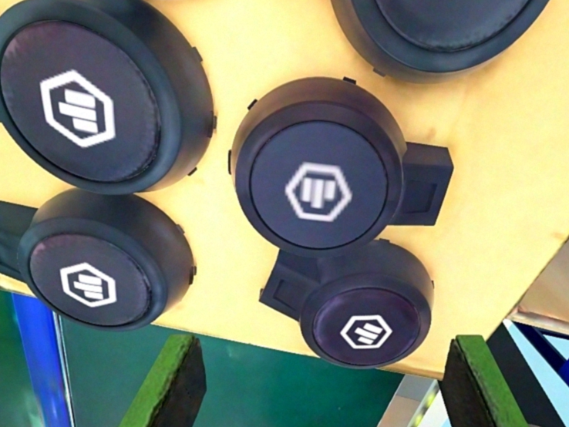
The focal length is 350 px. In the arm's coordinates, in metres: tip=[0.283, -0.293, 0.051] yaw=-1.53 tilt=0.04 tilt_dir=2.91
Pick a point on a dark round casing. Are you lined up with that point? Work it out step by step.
Dark round casing: pixel (391, 322)
Going straight down, the gripper lands at: (327, 231)
Error right in the image ~ 0.037 m
Error up in the image ~ -0.063 m
Image right, in the arm's axes = (cos(yaw), sin(yaw)) = (cos(-1.53), sin(-1.53)) = (0.041, -0.999)
Image up, in the arm's axes = (-sin(yaw), cos(yaw)) = (0.999, 0.041)
Move = error right * image right + error up * image up = 0.037 * (0.041, -0.999) + (-0.063) * (0.999, 0.041) = (-0.061, -0.040) m
Target = tip + move = (0.283, -0.293) + (-0.061, -0.040) = (0.222, -0.333) m
Length of the move = sqrt((-0.061)**2 + (-0.040)**2) = 0.073 m
Lined up (within 0.02 m)? 0.073 >= 0.02, so no
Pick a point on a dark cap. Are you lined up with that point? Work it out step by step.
Dark cap: pixel (326, 198)
Going straight down, the gripper lands at: (327, 231)
Error right in the image ~ 0.000 m
Error up in the image ~ 0.018 m
Image right, in the arm's axes = (cos(yaw), sin(yaw)) = (cos(-1.53), sin(-1.53)) = (0.041, -0.999)
Image up, in the arm's axes = (-sin(yaw), cos(yaw)) = (0.999, 0.041)
Move = error right * image right + error up * image up = 0.000 * (0.041, -0.999) + 0.018 * (0.999, 0.041) = (0.018, 0.001) m
Target = tip + move = (0.283, -0.293) + (0.018, 0.001) = (0.301, -0.292) m
Length of the move = sqrt(0.018**2 + 0.001**2) = 0.018 m
Lined up (within 0.02 m)? 0.018 < 0.02, so yes
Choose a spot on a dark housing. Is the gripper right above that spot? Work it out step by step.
Dark housing: pixel (411, 166)
Going straight down, the gripper lands at: (327, 231)
Error right in the image ~ 0.040 m
Error up in the image ~ 0.030 m
Image right, in the arm's axes = (cos(yaw), sin(yaw)) = (cos(-1.53), sin(-1.53)) = (0.041, -0.999)
Image up, in the arm's axes = (-sin(yaw), cos(yaw)) = (0.999, 0.041)
Move = error right * image right + error up * image up = 0.040 * (0.041, -0.999) + 0.030 * (0.999, 0.041) = (0.032, -0.039) m
Target = tip + move = (0.283, -0.293) + (0.032, -0.039) = (0.315, -0.332) m
Length of the move = sqrt(0.032**2 + (-0.039)**2) = 0.050 m
Lined up (within 0.02 m)? 0.050 >= 0.02, so no
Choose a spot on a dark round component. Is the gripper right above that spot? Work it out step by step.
Dark round component: pixel (140, 94)
Going straight down, the gripper lands at: (327, 231)
Error right in the image ~ -0.077 m
Error up in the image ~ 0.064 m
Image right, in the arm's axes = (cos(yaw), sin(yaw)) = (cos(-1.53), sin(-1.53)) = (0.041, -0.999)
Image up, in the arm's axes = (-sin(yaw), cos(yaw)) = (0.999, 0.041)
Move = error right * image right + error up * image up = -0.077 * (0.041, -0.999) + 0.064 * (0.999, 0.041) = (0.061, 0.080) m
Target = tip + move = (0.283, -0.293) + (0.061, 0.080) = (0.344, -0.213) m
Length of the move = sqrt(0.061**2 + 0.080**2) = 0.101 m
Lined up (within 0.02 m)? 0.101 >= 0.02, so no
